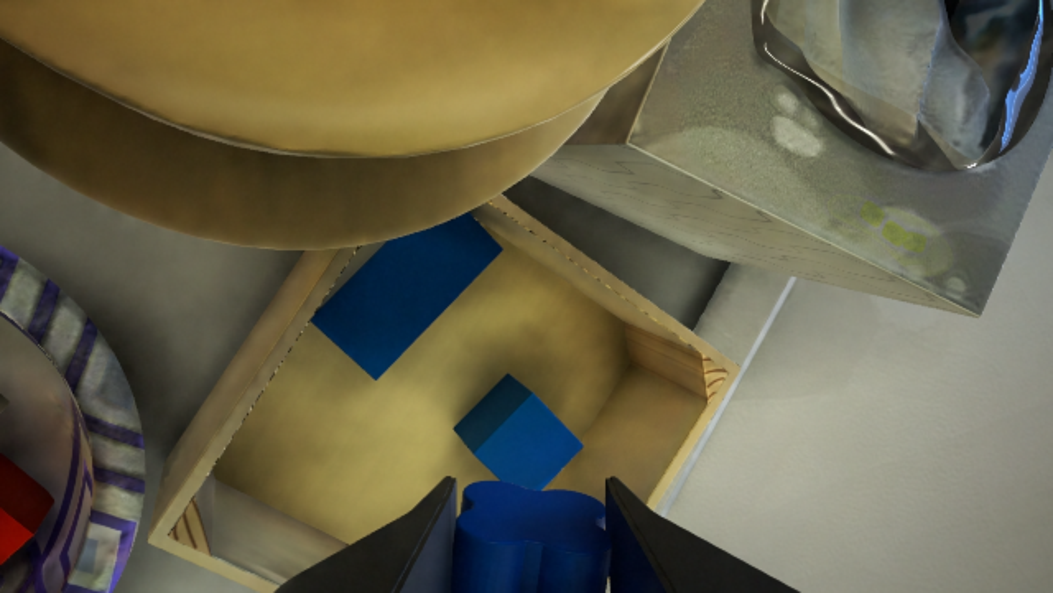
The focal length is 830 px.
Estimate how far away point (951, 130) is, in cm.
21.6
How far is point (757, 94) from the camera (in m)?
0.180
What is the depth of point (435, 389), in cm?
30.0
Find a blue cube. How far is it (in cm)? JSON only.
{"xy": [519, 430], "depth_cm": 28.1}
